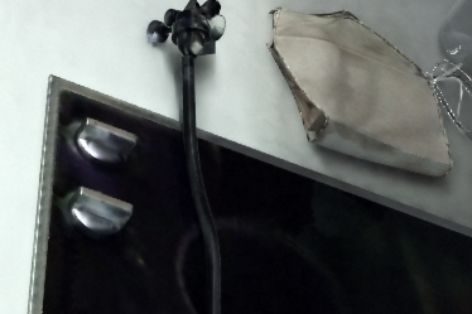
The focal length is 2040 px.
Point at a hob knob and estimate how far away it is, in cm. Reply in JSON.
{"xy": [106, 222], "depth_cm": 146.6}
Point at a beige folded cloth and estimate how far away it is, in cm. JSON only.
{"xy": [369, 93], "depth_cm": 168.7}
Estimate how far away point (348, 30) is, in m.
1.749
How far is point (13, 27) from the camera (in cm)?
158.1
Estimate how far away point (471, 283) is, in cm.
161.8
